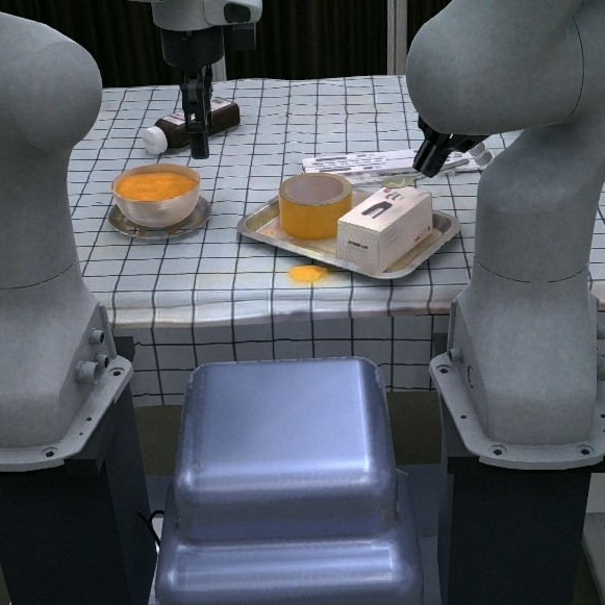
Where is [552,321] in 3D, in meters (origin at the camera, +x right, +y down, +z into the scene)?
(0.232, 0.017, 0.970)

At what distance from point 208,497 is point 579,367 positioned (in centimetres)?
35.9

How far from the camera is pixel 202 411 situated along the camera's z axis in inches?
40.22

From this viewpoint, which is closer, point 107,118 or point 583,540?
point 107,118

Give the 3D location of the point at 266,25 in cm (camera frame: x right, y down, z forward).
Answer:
(-7.4, -56.4, 213.3)

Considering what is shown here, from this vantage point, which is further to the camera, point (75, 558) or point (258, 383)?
point (75, 558)

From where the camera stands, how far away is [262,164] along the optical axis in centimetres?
155.7

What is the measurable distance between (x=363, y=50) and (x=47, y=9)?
73.4 cm

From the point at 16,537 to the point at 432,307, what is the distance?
53.9cm

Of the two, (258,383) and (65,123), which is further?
(258,383)

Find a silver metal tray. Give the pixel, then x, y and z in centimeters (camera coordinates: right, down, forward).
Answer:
(251,224), at (-6.7, -10.3, 137.8)

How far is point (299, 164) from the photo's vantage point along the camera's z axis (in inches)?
61.03

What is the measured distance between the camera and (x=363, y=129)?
1.654 meters

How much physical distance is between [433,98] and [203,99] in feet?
1.537

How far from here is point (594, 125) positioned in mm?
897

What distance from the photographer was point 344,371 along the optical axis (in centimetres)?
106.7

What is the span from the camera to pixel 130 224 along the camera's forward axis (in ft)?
4.634

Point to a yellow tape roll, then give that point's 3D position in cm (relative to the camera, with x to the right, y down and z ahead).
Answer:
[324, 202], at (2.8, -12.7, 133.0)

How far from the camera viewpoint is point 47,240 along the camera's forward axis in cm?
98.2
